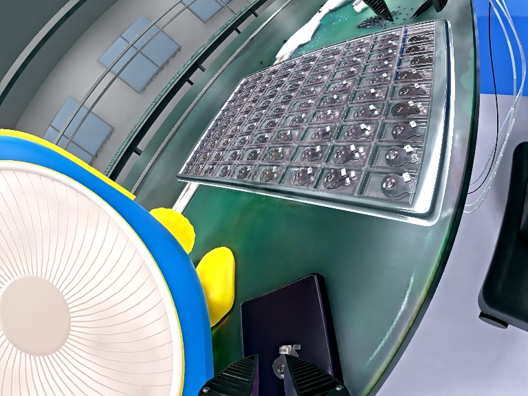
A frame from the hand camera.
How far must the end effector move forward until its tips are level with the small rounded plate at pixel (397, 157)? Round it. Around 0.03 m to go.
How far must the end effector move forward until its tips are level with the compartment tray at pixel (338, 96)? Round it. Around 0.11 m to go.
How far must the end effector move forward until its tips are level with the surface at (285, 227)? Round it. Around 0.09 m to go.
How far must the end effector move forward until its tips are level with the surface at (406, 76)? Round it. Around 0.05 m to go.
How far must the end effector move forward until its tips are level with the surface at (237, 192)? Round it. Around 0.17 m to go.
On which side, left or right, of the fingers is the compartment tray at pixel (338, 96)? right
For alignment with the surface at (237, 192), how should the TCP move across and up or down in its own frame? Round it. Move 0.04 m left and 0.13 m up.
